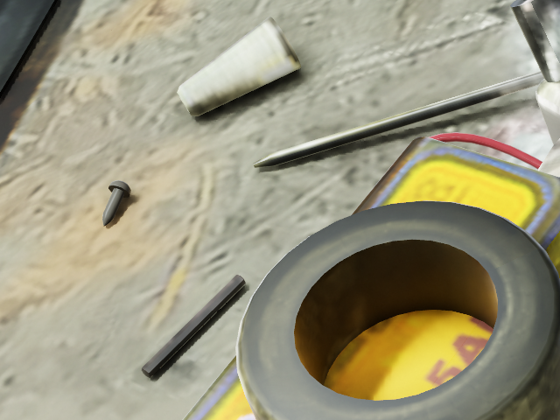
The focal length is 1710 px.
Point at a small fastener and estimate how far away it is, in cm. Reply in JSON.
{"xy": [118, 192], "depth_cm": 54.5}
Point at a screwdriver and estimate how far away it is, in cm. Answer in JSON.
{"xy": [519, 85], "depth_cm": 52.5}
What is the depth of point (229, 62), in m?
0.560
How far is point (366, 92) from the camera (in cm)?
55.5
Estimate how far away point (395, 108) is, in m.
0.546
